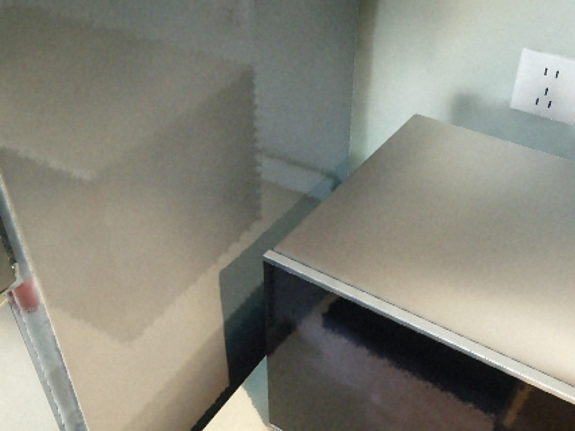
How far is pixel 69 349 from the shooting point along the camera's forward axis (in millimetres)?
591

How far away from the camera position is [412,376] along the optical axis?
570 mm

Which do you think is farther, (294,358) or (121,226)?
(294,358)

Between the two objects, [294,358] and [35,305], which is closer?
[35,305]

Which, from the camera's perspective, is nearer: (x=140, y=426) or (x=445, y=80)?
(x=140, y=426)

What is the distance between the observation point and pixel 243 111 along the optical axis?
0.70m

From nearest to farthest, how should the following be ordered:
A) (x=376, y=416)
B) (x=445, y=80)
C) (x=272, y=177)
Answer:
(x=376, y=416) < (x=272, y=177) < (x=445, y=80)

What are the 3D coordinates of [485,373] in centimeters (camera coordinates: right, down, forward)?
(15.8, 12.6, 51.7)

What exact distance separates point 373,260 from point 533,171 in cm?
23.8

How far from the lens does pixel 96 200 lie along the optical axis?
0.56 m

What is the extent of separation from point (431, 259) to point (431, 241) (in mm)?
25

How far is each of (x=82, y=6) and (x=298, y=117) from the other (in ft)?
1.25

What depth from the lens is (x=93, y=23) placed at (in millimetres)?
489

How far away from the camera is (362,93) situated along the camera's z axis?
99.9 centimetres

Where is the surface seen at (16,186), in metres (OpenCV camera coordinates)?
(-0.198, -0.021, 0.479)

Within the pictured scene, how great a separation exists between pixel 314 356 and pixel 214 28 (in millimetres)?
329

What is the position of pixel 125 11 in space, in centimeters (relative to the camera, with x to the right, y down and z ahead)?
(-12.7, -16.0, 51.2)

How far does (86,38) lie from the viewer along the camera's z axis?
48.8 cm

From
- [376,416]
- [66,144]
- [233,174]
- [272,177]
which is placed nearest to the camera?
[66,144]

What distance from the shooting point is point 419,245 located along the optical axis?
61.1 centimetres

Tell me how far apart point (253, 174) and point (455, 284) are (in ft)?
0.97

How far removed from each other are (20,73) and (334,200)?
32.8cm

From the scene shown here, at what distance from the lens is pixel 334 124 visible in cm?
91.6
